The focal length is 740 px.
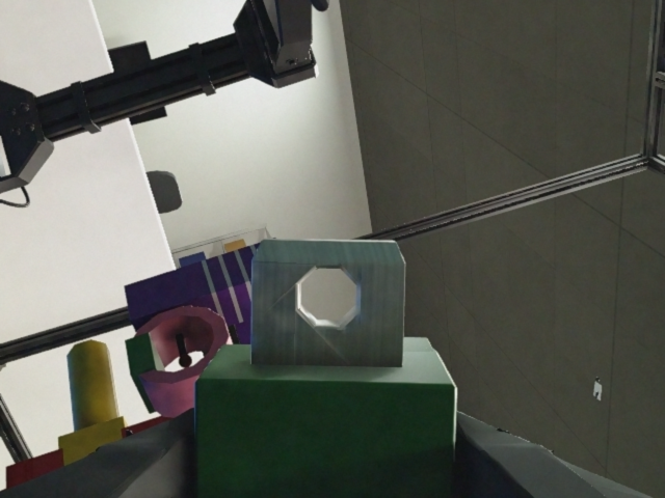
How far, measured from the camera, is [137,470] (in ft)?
0.38

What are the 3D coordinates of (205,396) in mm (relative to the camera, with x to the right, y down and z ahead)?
(-23, 27, 135)

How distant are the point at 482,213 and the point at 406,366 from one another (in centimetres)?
95.3

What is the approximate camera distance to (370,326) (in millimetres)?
145

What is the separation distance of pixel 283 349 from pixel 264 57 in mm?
564

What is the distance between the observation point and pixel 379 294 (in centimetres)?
14.4

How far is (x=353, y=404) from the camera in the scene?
13.4 cm

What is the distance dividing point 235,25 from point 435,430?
23.96 inches

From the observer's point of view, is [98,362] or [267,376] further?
[98,362]

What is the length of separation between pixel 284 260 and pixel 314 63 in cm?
53.4

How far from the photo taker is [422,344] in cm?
16.6

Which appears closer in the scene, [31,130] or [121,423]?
[121,423]

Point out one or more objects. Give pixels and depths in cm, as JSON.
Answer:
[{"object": "green block", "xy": [386, 416], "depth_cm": 13.4}]

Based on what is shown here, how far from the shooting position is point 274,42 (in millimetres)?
615

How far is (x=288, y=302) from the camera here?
0.14m

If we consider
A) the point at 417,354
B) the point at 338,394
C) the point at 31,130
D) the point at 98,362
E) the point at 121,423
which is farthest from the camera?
the point at 31,130

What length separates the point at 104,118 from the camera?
0.68m

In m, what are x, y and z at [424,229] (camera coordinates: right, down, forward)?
(0.131, -0.027, 1.057)
